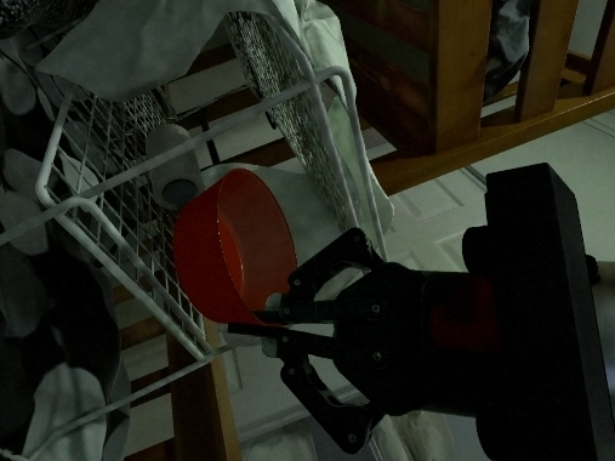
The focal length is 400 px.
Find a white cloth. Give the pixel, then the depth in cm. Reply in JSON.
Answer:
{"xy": [125, 35], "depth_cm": 30.6}

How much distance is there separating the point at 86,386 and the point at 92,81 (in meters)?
0.307

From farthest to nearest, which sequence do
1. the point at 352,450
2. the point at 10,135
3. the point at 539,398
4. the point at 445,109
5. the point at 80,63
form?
the point at 445,109, the point at 10,135, the point at 80,63, the point at 352,450, the point at 539,398

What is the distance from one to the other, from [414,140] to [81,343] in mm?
692

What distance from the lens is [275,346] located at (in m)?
0.259

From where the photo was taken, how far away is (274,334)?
0.847 feet

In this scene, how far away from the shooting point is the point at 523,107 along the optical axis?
0.769 meters

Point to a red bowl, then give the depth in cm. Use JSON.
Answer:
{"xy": [237, 243], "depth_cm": 34.7}

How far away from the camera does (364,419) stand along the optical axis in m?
0.226

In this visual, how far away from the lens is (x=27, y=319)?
1.259ft

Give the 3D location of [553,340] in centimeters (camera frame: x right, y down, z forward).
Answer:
(7.4, 3.3, 13.4)

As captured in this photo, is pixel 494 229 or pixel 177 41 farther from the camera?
pixel 177 41

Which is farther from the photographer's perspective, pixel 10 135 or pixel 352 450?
pixel 10 135

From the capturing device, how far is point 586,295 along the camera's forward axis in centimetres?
15.4

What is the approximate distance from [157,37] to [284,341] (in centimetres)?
25.6

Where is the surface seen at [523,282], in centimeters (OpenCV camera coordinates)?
(7.1, 1.6, 14.3)

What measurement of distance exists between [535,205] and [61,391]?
440mm

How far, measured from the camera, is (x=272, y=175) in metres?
0.560

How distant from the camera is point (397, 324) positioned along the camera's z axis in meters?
0.236

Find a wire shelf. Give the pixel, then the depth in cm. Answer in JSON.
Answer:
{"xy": [308, 81], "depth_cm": 24.4}
